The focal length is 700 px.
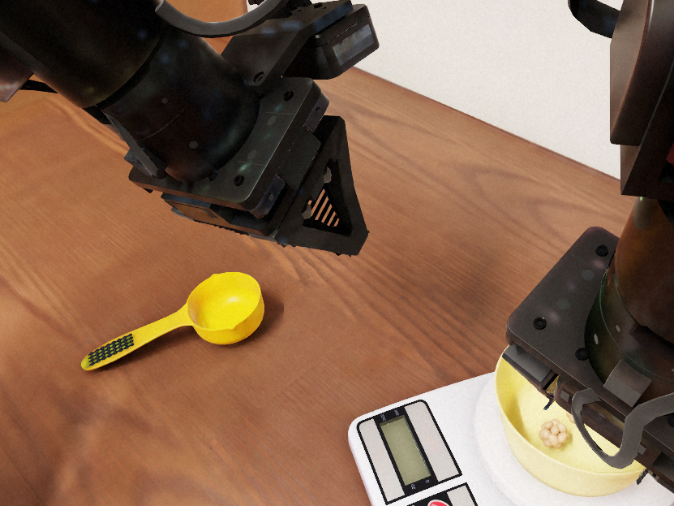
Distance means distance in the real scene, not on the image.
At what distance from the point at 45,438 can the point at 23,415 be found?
3.3cm

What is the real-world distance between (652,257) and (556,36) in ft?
1.977

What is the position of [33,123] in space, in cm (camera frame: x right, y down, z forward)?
(-38.1, -16.2, 89.1)

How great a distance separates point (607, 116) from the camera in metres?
0.733

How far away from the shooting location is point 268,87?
1.043 feet

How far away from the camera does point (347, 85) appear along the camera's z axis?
94.1 centimetres

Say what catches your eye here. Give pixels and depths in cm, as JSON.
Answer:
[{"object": "yellow measuring scoop", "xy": [207, 309], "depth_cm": 62.5}]

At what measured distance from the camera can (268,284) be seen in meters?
0.655

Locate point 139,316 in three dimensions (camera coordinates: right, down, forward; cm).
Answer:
(-17.6, 5.6, 63.1)

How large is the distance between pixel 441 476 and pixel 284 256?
28.4cm

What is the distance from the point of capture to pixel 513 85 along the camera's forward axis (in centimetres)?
80.3

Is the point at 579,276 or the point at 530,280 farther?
the point at 530,280

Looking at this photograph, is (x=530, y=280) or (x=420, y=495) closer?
(x=420, y=495)

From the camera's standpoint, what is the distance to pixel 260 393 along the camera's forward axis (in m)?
0.561

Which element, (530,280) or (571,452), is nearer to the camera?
(571,452)

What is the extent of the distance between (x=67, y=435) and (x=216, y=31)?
0.381 m

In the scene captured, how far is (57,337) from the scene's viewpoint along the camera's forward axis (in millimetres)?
615

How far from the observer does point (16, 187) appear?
2.585 ft
